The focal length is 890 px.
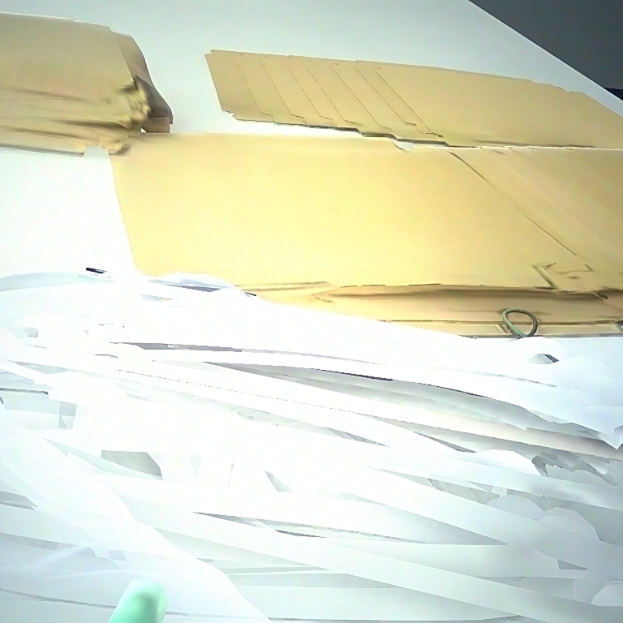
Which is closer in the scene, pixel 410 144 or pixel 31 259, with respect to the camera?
pixel 31 259

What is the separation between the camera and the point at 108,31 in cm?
101.1

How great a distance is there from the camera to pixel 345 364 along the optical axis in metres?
0.374

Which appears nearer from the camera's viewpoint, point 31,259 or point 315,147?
point 31,259

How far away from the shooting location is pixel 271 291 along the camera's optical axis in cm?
57.0

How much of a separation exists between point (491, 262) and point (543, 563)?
1.259 feet

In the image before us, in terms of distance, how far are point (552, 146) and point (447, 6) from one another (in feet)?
2.963

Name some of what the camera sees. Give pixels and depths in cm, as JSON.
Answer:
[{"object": "strip", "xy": [512, 432], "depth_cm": 34.2}]

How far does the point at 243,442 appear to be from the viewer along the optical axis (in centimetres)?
32.9

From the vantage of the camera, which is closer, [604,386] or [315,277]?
[604,386]

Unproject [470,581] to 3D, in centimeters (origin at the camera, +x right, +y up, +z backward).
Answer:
(4.8, -8.1, -27.0)

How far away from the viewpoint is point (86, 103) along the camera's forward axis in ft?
2.668

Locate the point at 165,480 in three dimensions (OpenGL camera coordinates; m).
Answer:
(-0.055, -0.064, -0.339)

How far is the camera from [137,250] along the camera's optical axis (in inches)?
23.95

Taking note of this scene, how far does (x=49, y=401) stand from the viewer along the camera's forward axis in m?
0.386

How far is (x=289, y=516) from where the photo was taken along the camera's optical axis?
0.313 m

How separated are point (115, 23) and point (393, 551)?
1.092m

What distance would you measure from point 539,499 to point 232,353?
0.165m
